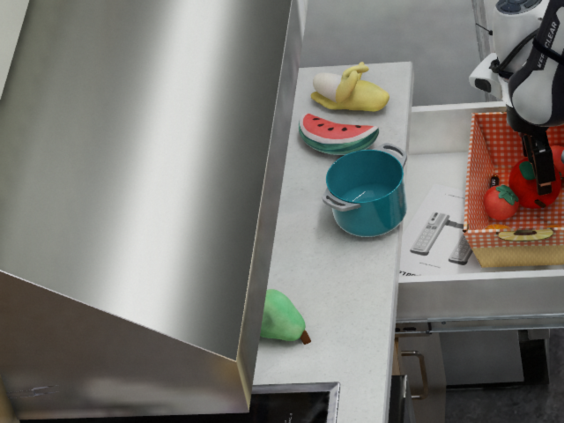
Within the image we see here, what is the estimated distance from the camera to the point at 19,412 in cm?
208.8

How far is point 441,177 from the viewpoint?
3320 mm

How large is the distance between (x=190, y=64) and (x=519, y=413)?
179.7 centimetres

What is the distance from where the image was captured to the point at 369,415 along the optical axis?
9.083 feet

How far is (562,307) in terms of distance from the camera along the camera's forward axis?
303.8 cm

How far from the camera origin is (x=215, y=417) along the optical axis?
110.31 inches

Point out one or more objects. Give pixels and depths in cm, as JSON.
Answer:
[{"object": "drawer rail", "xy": [402, 328], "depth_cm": 309.3}, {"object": "watermelon plush toy", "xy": [352, 138], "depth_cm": 311.6}, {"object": "banana plush toy", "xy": [328, 97], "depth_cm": 321.5}, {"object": "light red plush toy", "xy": [497, 201], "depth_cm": 318.6}, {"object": "teal pot", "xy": [357, 175], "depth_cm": 306.2}]

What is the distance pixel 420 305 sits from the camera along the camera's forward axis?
10.053 feet

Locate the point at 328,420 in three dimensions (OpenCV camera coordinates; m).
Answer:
(0.062, 0.280, 2.767)

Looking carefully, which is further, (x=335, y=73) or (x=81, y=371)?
(x=335, y=73)

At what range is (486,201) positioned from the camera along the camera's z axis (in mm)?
3198

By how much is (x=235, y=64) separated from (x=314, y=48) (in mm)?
1109

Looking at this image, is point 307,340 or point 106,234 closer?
point 106,234

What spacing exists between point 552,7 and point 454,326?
21.43 inches

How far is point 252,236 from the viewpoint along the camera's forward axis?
2.125 m

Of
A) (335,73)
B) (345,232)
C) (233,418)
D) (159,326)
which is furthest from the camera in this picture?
(335,73)

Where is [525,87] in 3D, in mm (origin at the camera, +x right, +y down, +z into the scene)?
(341, -173, 2897)

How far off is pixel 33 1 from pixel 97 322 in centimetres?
40.9
